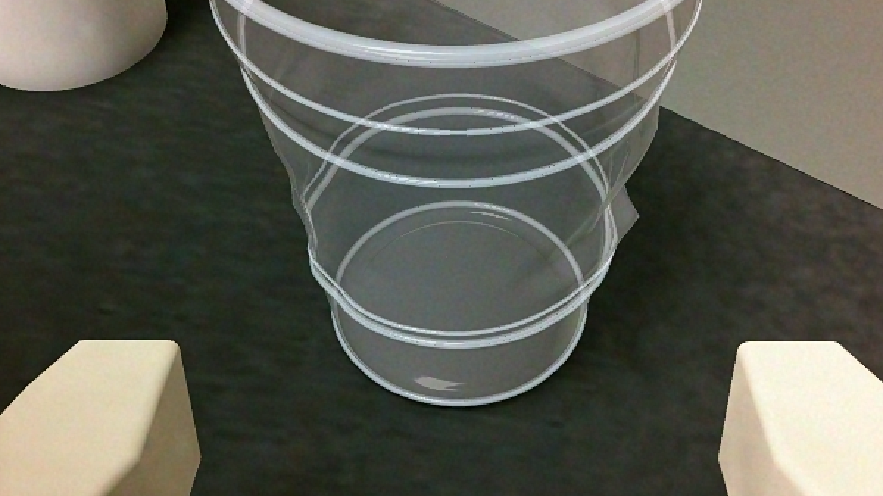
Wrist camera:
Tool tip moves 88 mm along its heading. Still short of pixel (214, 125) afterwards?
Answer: yep
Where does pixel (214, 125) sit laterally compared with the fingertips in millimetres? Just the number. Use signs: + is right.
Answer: -75
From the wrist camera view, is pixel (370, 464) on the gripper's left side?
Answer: yep
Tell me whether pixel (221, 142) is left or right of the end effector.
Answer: left
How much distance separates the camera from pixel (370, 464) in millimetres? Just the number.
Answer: 235
